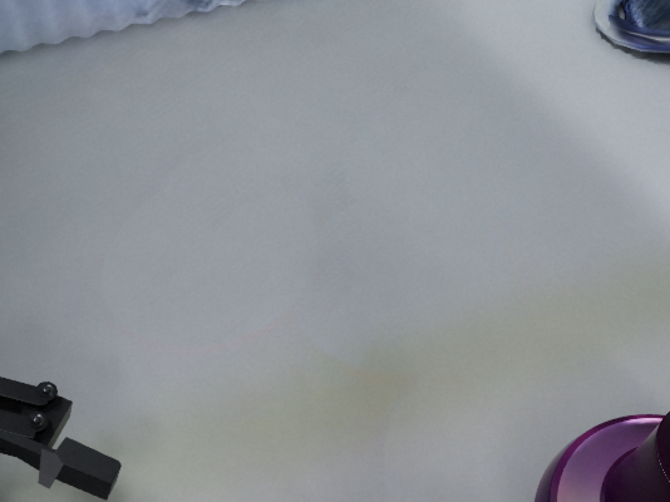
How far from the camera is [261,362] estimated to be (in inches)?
12.93

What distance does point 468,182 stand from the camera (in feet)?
1.331

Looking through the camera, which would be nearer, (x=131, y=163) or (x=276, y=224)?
(x=276, y=224)

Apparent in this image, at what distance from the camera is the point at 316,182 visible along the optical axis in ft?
1.330

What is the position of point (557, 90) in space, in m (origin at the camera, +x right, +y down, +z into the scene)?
(0.127, -0.091, 0.461)

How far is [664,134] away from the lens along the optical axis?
0.433 meters

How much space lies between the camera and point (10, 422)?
241mm

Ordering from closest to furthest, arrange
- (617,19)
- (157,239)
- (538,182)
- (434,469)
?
(434,469), (157,239), (538,182), (617,19)

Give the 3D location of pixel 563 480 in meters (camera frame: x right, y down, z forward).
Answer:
(0.065, 0.065, 0.230)

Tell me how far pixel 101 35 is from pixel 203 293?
0.750 feet

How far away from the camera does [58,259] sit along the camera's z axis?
36.8 centimetres

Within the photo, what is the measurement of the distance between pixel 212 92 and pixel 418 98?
4.60 inches

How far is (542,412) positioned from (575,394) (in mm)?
16

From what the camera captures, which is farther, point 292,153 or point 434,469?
point 292,153

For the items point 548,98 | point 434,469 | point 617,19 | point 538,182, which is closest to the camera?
point 434,469

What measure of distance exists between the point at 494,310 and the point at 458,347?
0.026 meters

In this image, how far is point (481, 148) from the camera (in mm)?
424

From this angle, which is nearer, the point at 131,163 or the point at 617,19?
the point at 131,163

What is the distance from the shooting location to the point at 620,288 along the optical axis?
35.7cm

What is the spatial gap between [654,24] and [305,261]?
0.274 meters

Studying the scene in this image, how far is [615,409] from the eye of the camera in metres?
0.313

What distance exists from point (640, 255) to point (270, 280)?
0.557ft

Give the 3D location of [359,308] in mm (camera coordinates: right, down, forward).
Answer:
(11, 25, 348)
